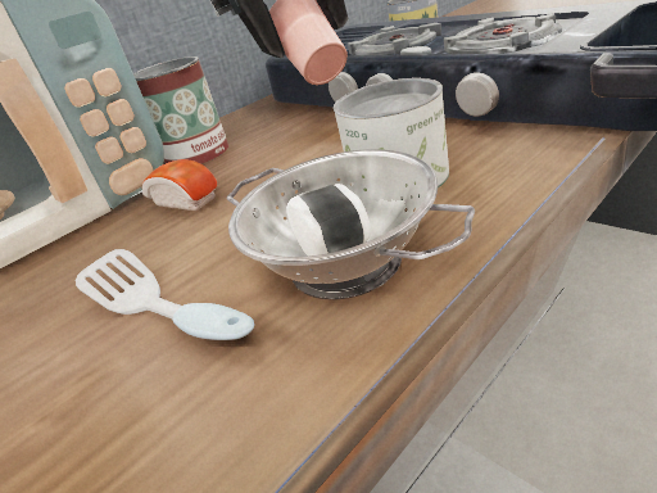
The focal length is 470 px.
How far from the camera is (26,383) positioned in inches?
8.60

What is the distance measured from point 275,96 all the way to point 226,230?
0.28m

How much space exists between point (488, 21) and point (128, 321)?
37.0cm

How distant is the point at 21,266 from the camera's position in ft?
1.06

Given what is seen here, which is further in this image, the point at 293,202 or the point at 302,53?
the point at 302,53

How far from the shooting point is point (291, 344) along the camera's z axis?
20.2cm

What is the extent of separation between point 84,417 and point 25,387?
0.05 metres

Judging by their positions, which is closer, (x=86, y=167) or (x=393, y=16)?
(x=86, y=167)

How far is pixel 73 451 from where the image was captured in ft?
0.59

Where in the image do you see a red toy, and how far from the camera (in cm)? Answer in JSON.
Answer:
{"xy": [172, 180], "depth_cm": 32.5}

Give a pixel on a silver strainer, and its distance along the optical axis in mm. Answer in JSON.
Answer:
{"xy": [358, 267], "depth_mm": 194}

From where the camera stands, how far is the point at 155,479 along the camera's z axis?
16.1 centimetres

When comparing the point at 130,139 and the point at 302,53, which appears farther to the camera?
the point at 130,139

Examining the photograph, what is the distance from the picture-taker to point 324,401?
0.17 meters

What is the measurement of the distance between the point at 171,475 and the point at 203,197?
206mm

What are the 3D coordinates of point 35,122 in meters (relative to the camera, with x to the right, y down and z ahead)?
(-0.188, -0.080, 0.303)

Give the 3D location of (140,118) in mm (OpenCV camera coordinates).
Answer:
(-147, -100, 370)

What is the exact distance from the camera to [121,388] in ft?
0.66

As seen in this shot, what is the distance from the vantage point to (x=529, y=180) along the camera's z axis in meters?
0.27
